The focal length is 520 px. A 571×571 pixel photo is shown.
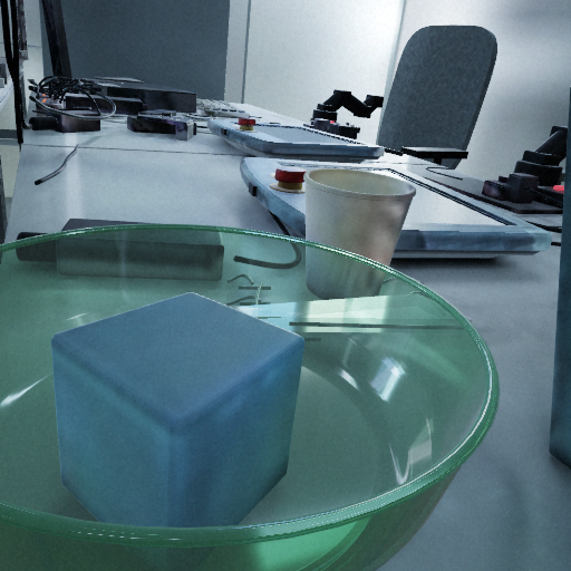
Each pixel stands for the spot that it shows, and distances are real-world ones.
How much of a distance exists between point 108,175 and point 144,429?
0.563 metres

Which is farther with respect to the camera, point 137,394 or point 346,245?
point 346,245

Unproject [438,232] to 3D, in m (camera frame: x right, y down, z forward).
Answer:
(0.123, -0.042, 0.417)

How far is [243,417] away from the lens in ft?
0.493

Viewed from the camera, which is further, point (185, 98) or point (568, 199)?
point (185, 98)

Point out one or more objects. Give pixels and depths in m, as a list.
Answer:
- keyboard (202, 106): 1.487 m
- blue block (174, 397): 0.134 m

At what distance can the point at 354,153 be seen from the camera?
864 mm

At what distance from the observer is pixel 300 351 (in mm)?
171

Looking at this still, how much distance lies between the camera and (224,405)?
0.139 m

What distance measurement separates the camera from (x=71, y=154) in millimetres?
715

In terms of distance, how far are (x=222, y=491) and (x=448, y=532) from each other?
3.35 inches

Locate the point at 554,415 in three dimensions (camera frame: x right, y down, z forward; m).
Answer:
(0.115, 0.055, 0.222)

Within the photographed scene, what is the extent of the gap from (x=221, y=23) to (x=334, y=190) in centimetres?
189.5

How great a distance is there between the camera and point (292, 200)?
0.458m

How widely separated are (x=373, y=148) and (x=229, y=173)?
0.279m

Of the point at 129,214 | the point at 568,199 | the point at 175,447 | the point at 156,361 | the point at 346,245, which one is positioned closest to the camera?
the point at 175,447

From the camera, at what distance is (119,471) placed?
14.7 cm

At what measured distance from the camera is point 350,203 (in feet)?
1.031
